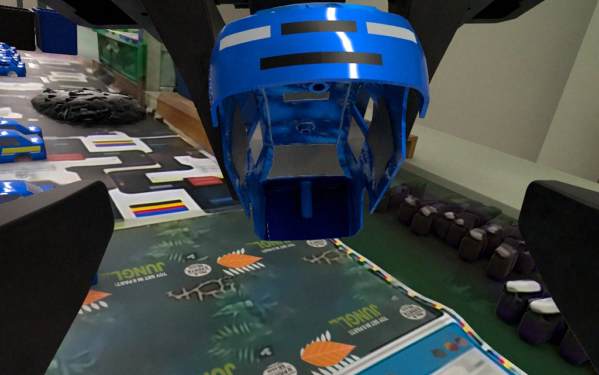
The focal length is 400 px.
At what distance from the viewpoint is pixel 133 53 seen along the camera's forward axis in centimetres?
94.4

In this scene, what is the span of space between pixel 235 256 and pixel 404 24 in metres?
0.358

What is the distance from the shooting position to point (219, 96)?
2.91 inches

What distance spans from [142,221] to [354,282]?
0.241 meters

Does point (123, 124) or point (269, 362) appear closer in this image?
point (269, 362)

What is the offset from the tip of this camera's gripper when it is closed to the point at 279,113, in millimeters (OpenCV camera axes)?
(-11, -32, 75)

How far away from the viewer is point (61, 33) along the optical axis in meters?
1.542

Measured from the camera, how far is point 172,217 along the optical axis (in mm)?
468

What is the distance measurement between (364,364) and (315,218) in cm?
15.4

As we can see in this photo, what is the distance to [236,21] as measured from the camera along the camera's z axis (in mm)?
79

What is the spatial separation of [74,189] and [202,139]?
26.17 inches

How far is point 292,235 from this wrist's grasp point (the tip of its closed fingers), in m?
0.115

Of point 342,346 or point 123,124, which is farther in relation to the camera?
point 123,124

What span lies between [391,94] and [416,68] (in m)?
0.038

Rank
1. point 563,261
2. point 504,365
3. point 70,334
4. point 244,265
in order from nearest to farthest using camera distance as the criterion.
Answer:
1. point 563,261
2. point 70,334
3. point 504,365
4. point 244,265

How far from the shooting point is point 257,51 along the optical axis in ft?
0.242

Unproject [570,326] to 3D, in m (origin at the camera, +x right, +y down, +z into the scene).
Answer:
(0.043, 0.022, 0.064)

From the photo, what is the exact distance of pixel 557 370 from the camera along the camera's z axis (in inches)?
13.95

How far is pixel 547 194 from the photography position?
6.9 cm

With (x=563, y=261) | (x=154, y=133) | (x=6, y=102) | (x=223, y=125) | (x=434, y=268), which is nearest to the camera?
(x=563, y=261)

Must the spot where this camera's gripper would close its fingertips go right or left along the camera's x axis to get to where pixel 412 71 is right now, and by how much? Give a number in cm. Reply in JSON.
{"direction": "right", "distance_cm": 1.8}

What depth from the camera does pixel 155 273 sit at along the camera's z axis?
36.4 cm

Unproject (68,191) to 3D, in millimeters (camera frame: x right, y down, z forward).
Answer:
(-38, 1, 66)

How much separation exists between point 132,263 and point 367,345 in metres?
0.222

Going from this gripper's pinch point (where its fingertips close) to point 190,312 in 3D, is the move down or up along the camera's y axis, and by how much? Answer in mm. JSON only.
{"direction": "down", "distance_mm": 96}

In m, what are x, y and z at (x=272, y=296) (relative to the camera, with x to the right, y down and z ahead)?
(-0.024, 0.097, 0.359)
